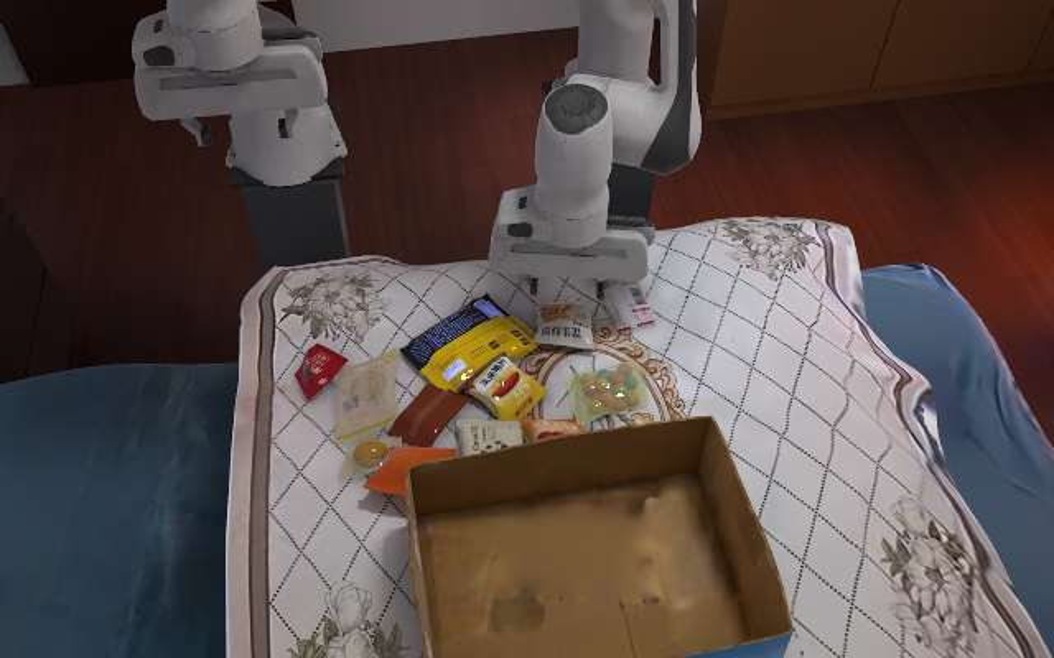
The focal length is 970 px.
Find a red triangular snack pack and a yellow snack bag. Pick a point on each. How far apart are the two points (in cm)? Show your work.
Red triangular snack pack: at (313, 372), depth ~ 123.6 cm
Yellow snack bag: at (489, 379), depth ~ 121.2 cm
Difference across the image ~ 22.4 cm
Depth difference = 123.6 - 121.2 = 2.4 cm
Straight-line distance = sqrt(difference across the image**2 + depth difference**2) = sqrt(22.4**2 + 2.4**2) = 22.5 cm
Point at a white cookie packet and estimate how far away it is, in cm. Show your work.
Position in the image: (570, 324)
Edge pixels: (538, 324), (591, 324)
Size in pixels = 591 - 538 = 53 px
Real size ~ 6.9 cm
Distance from the camera = focal length * real size / size in pixels = 970 * 6.9 / 53 = 126.3 cm
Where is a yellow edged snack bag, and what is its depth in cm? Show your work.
Position in the image: (379, 374)
Edge pixels: (338, 395), (394, 395)
Size in pixels = 394 - 338 = 56 px
Real size ~ 7.1 cm
Distance from the camera = focal length * real size / size in pixels = 970 * 7.1 / 56 = 123.0 cm
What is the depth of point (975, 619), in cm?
105.9
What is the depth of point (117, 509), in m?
1.467
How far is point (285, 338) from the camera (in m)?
1.321
